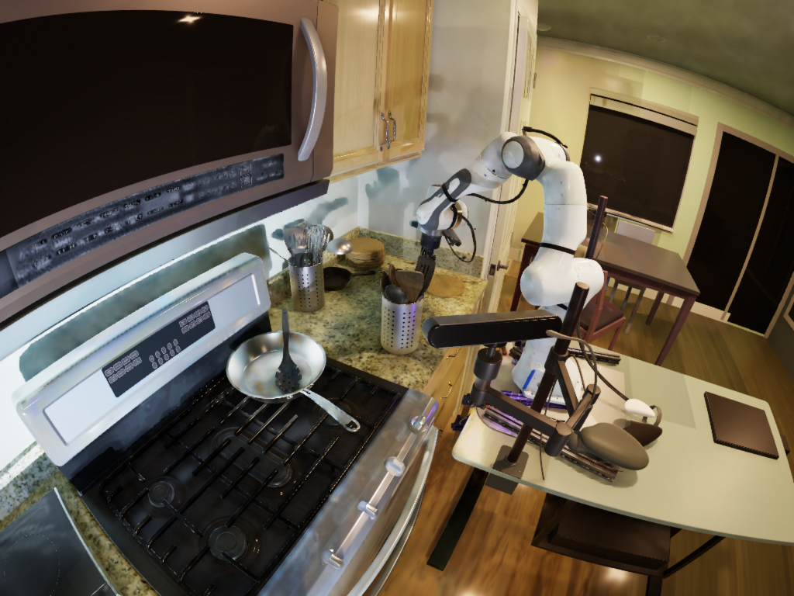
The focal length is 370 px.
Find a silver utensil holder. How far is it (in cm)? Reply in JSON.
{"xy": [385, 334], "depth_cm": 106.9}
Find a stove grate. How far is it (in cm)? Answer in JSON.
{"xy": [208, 433], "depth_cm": 74.6}
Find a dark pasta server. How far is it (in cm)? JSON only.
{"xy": [284, 376], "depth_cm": 91.8}
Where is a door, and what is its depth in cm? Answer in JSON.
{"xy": [528, 44], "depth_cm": 119.6}
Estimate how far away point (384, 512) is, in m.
0.739
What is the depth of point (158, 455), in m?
0.708
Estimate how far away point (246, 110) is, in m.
0.490
